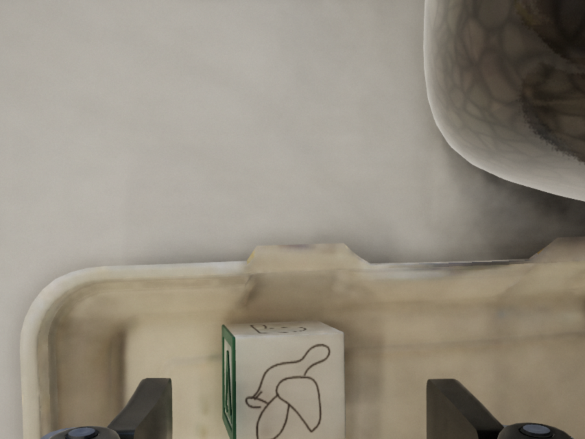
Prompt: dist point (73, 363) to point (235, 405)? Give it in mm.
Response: 47 mm

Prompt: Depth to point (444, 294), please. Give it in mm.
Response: 204 mm

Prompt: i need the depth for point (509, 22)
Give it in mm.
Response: 126 mm

